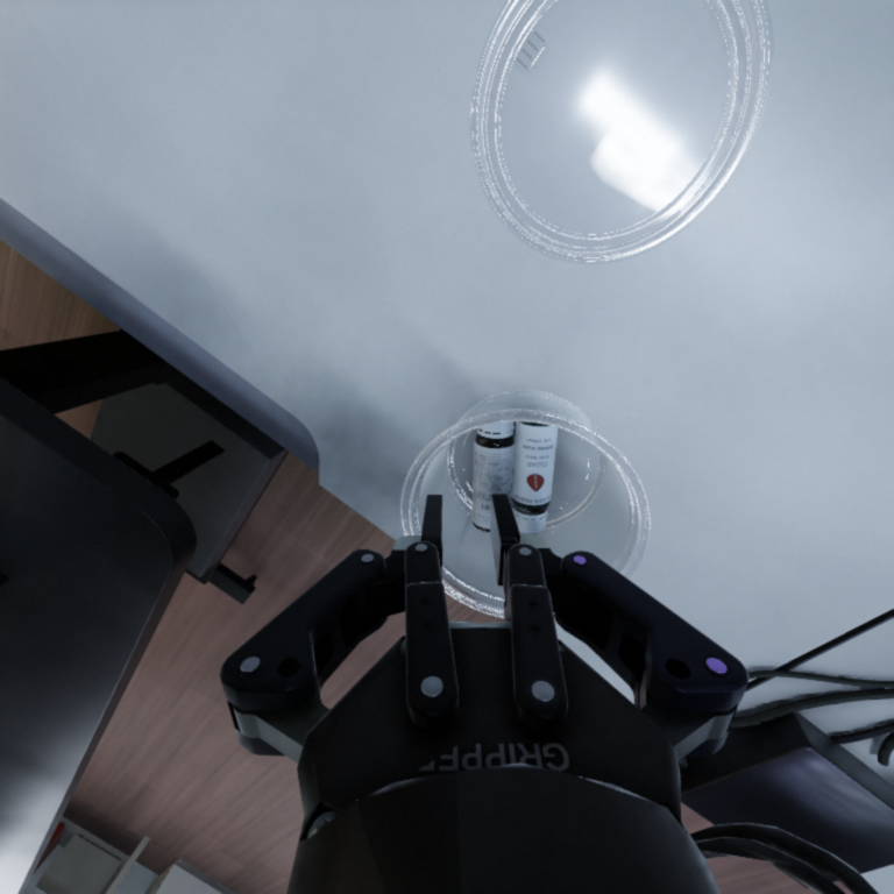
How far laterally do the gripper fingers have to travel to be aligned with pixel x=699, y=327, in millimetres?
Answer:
121 mm right
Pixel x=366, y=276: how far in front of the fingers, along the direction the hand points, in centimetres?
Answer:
~9.2 cm
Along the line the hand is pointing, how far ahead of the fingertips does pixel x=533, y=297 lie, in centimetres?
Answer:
~7.4 cm
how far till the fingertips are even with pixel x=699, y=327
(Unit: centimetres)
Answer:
~5.7 cm
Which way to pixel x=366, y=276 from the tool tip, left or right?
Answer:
left
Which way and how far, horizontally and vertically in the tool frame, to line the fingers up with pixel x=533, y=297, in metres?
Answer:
0.038 m right; 0.091 m up
